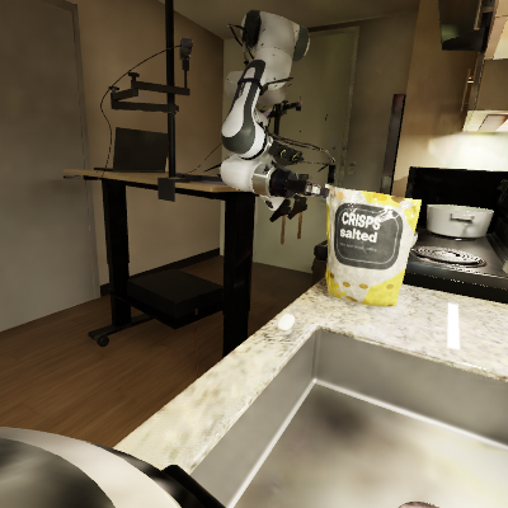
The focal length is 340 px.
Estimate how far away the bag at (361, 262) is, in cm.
80.7
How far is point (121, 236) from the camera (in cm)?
205.3
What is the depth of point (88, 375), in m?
1.853
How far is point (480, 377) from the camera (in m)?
0.592
